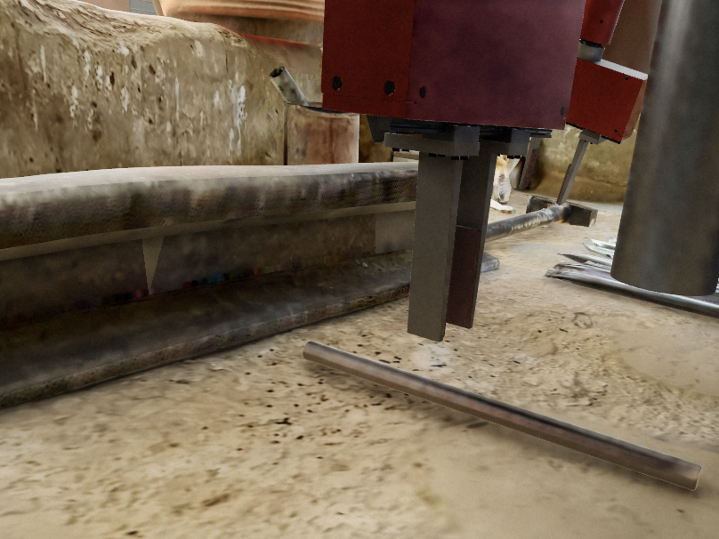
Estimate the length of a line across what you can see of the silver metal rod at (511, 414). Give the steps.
True size ≈ 23.1 cm
Edge pixels: (305, 345), (699, 478)
Size in the image = sqrt((699 - 305)^2 + (478 - 345)^2) = 416 px
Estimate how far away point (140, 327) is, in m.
0.401
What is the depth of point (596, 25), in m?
0.783
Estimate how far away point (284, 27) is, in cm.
101.5
